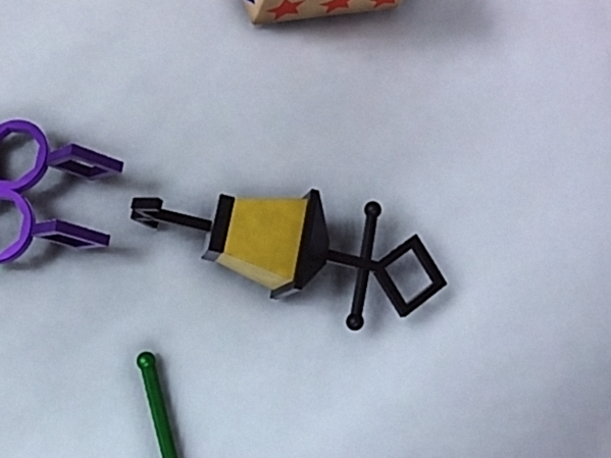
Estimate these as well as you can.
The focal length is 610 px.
> Tell me the distance from the camera to the street lamp seen at x=290, y=230. Report lengths in centimetres.
roughly 15.4 cm
> Say the depth of the point at x=505, y=352. Report lengths in centimetres.
roughly 19.5 cm
> In terms of depth, which comes first from the camera: the point at x=400, y=332 or the point at x=598, y=35?
the point at x=400, y=332
> Can you tell how far the point at x=367, y=267 is from the camera? Report lengths in centimetres.
roughly 16.7 cm
